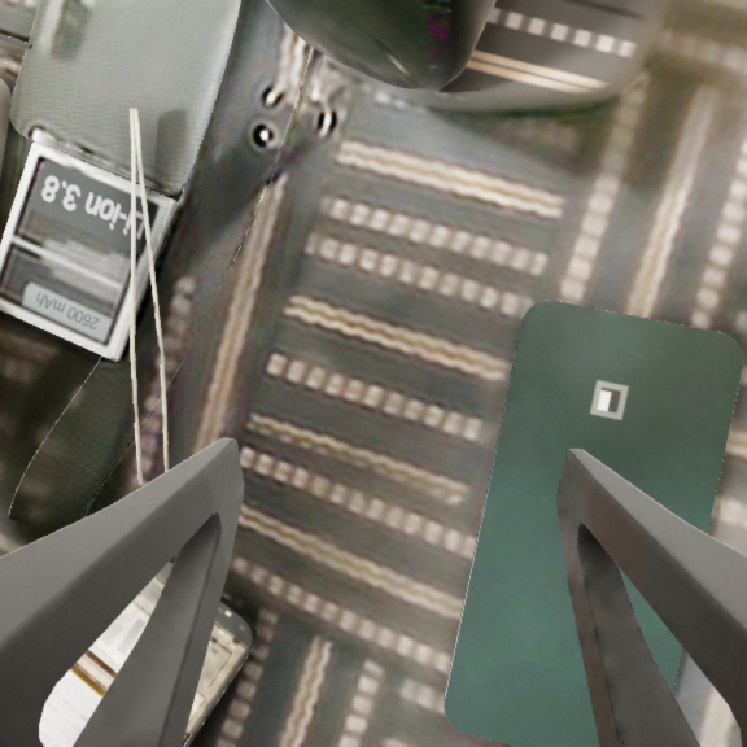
- Would the tool's pointing direction hit within 0.05 m of the silver metal tweezers? (Y/N)
= N.
- I need to know whether the point at 170,186 is less than 0.1 m from the hand's fingertips. (Y/N)
= N.
- Is the point at 292,477 located on the left relative to the gripper in this image? (Y/N)
= Y.
